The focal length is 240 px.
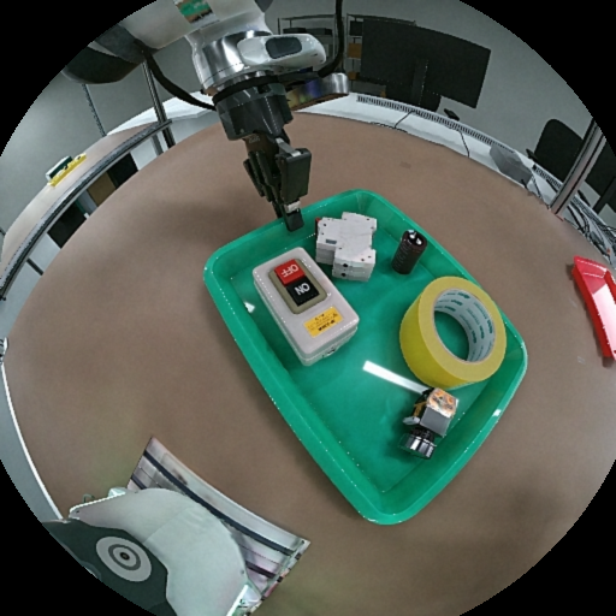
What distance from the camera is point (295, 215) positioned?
267 mm

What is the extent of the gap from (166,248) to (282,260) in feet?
0.75

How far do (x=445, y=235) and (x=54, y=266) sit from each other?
33.35 inches

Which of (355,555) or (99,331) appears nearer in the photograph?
(355,555)

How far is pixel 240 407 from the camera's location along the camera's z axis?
0.21 meters

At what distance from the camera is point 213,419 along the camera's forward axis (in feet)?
0.68

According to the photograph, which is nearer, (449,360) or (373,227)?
(449,360)

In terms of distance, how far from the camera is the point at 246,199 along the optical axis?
0.37 m

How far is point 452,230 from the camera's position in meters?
0.33

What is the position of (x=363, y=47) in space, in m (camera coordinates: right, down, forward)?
(0.269, -1.252, 0.609)

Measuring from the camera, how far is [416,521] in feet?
0.48

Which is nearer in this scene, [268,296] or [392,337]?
[268,296]

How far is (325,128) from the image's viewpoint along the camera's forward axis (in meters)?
0.55

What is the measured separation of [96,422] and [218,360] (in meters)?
0.20

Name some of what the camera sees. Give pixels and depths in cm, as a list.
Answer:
- white circuit breaker [355,229]: 26.2 cm
- switch box [325,319]: 19.4 cm
- cylindrical capacitor [414,243]: 23.5 cm
- yellow tape roll [458,297]: 21.9 cm

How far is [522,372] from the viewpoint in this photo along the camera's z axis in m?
0.18

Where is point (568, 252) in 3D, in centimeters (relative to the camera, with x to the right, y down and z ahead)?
(68.2, -14.7, 33.2)

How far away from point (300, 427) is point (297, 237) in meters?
0.22
